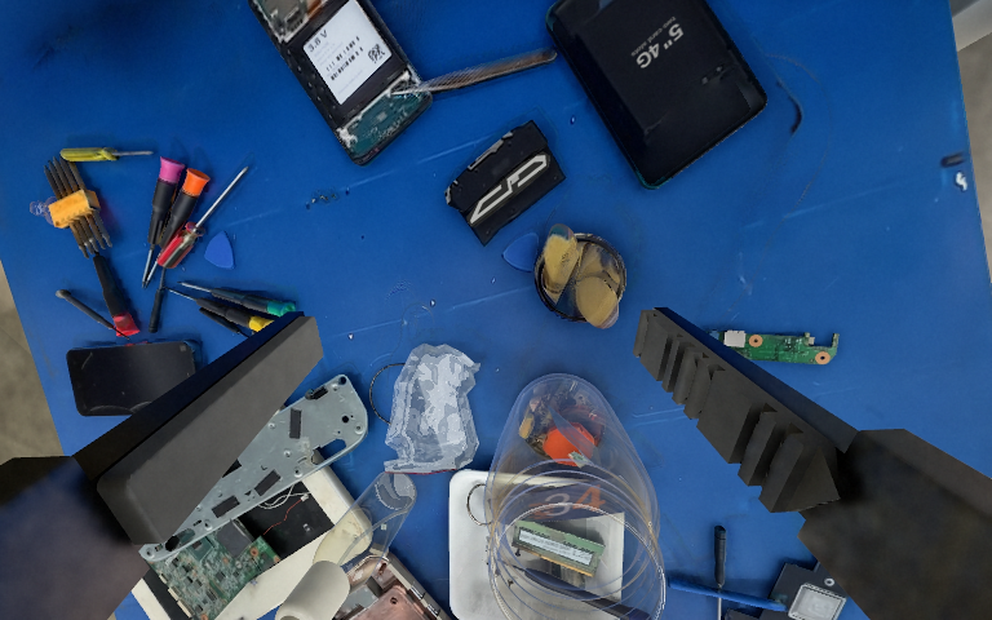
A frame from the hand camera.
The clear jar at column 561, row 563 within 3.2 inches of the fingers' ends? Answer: No
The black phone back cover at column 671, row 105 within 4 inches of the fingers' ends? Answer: No
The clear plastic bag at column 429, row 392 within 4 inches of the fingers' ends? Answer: No
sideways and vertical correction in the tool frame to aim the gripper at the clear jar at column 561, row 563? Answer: 1.5 inches to the right, then 5.7 inches down
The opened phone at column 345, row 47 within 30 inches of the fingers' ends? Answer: Yes
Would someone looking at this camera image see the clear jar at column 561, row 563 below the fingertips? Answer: Yes
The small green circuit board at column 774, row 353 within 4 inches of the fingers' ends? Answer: No
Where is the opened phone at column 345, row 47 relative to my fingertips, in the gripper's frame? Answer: 4.0 inches to the left, then 4.9 inches up, then 9.6 inches forward
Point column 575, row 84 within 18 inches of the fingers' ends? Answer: Yes
